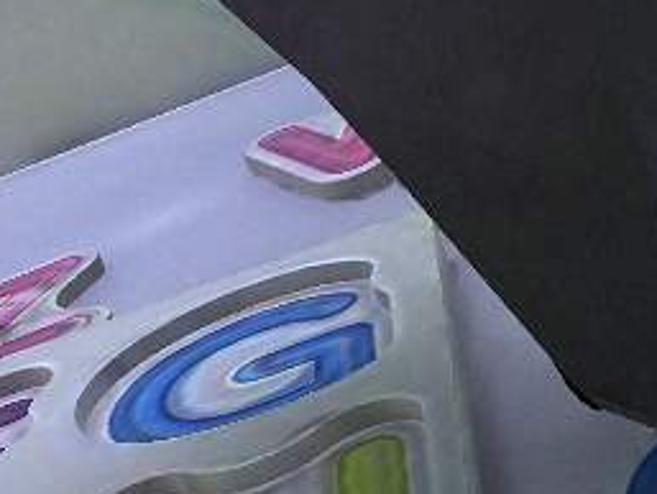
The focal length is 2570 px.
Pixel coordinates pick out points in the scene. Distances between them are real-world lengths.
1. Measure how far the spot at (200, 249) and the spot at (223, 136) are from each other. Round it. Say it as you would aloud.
six centimetres
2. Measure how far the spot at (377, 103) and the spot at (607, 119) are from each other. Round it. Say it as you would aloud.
three centimetres
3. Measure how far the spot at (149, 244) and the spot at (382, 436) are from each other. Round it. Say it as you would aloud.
twelve centimetres
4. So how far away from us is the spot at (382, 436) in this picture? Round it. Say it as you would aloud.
twenty-nine centimetres
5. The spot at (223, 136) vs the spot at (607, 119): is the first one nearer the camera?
no
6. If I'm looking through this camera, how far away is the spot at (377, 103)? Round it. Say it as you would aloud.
twenty-three centimetres
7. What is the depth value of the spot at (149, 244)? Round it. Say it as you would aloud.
forty-one centimetres
